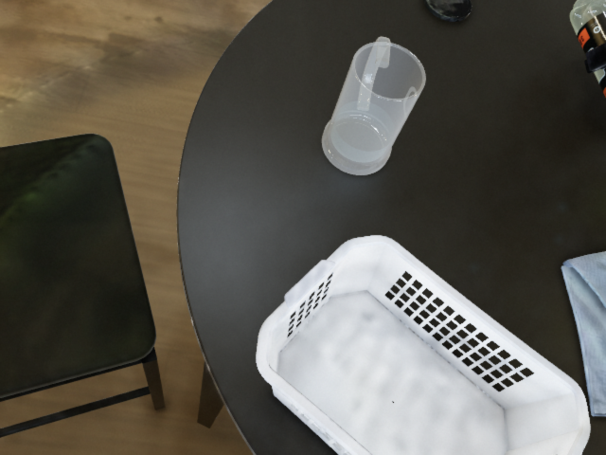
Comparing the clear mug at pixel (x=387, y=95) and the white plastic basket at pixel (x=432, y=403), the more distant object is the clear mug.
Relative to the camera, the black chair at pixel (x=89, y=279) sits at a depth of 37 inches.
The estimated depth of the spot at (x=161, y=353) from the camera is 53 inches.
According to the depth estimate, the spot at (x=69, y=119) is 63 inches from the camera.
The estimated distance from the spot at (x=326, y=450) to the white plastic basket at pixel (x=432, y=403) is 5 inches.
